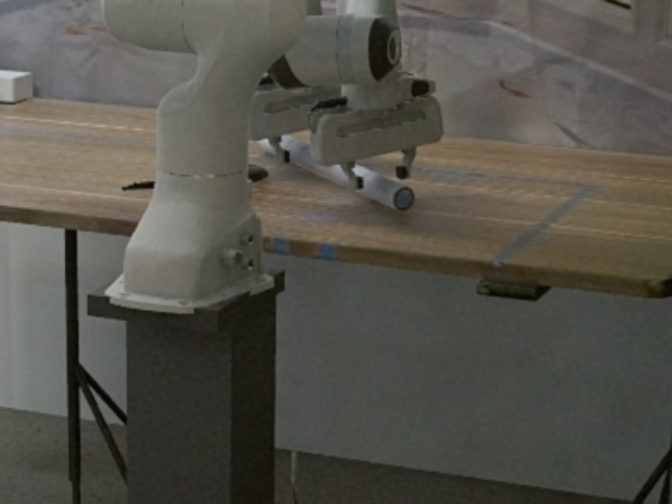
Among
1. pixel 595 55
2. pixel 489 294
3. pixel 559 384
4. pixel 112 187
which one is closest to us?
pixel 489 294

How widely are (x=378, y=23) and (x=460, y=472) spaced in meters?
1.774

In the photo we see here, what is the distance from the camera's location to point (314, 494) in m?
4.515

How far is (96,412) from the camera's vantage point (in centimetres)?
422.0

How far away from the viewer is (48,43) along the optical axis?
3.947 meters

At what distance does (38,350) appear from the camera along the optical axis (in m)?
4.945

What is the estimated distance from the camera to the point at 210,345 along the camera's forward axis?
8.804ft

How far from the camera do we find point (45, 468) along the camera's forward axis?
15.192ft

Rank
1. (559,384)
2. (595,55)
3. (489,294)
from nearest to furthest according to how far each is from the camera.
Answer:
(489,294), (595,55), (559,384)

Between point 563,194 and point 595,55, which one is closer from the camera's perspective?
point 563,194

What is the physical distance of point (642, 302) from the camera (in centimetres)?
440.9

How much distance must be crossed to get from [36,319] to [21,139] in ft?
4.452

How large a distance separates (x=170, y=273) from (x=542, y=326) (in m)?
1.983

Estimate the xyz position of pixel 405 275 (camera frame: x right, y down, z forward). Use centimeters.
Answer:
(14.2, 4.7, 458.0)

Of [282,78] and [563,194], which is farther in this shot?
[563,194]

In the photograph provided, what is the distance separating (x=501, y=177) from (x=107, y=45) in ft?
2.811

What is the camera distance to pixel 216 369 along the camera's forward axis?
2.688 meters

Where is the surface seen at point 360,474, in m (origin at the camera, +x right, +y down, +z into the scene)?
(0.052, 0.461, 4.636)

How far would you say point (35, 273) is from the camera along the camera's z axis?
16.082 feet

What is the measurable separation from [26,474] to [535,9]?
1.628 metres

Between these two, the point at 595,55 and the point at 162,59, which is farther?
the point at 162,59

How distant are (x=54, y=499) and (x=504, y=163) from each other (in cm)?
141.9

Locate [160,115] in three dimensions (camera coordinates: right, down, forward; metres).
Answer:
(-0.210, -0.163, 2.669)
